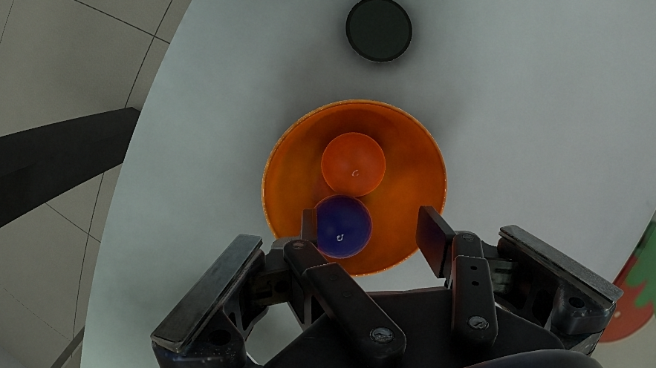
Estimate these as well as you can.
Would a 3 inches slot accommodate the orange ball at (353, 171) widthwise? Format: JSON

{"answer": true}

